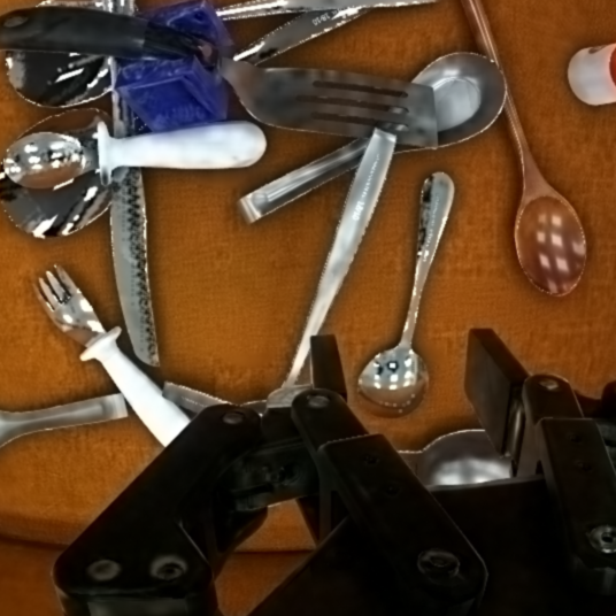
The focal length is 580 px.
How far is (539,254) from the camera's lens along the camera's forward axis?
1.035 ft

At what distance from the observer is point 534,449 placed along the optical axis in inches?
4.24

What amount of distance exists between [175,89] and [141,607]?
8.99 inches

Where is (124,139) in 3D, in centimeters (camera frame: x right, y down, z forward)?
(-9.0, -8.2, 26.9)

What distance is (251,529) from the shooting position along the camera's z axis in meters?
0.120

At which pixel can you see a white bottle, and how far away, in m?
(590,69), 0.266 m

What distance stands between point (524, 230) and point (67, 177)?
24.4 cm

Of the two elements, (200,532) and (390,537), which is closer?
(390,537)

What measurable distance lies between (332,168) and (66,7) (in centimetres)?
15.6

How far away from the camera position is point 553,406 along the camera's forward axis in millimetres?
117

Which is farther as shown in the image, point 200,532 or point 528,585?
point 200,532

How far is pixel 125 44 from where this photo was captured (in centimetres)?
23.0

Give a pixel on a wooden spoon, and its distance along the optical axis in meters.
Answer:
(551,259), 0.316 meters

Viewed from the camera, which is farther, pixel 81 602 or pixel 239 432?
pixel 239 432

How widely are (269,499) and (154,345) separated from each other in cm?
20.6

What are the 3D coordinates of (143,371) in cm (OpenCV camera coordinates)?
(-9.4, 3.7, 32.5)

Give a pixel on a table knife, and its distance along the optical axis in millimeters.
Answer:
(131,264), 300 millimeters

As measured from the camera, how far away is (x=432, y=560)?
7.3 centimetres

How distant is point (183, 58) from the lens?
240mm

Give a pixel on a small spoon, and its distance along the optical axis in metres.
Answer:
(390, 398), 0.332 metres

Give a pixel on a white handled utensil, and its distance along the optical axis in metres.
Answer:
(38, 152), 0.252 metres

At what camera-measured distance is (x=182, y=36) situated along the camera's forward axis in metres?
0.241
